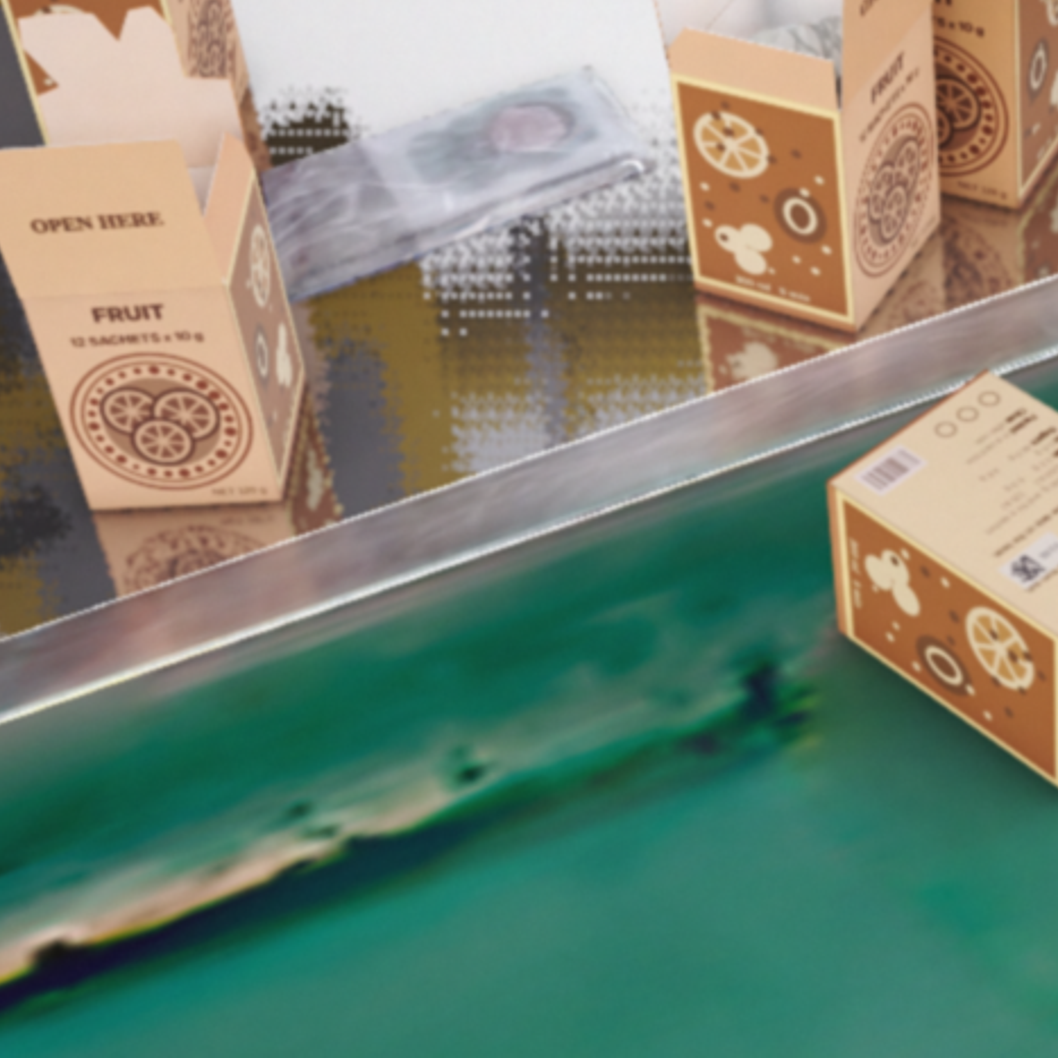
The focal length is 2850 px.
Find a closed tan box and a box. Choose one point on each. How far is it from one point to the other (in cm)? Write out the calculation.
Closed tan box: pixel (1009, 524), depth ≈ 88.4 cm
Box: pixel (100, 218), depth ≈ 95.0 cm
Offset in the image plane ≈ 30.9 cm
Depth offset = 95.0 − 88.4 = 6.6 cm
Total distance = √(offset in the image plane² + depth offset²) = √(30.9² + 6.6²) = 31.6 cm
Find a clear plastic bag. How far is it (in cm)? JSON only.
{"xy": [381, 180], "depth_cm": 116.9}
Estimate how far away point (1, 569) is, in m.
1.039
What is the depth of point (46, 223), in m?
0.953
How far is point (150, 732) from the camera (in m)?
0.969
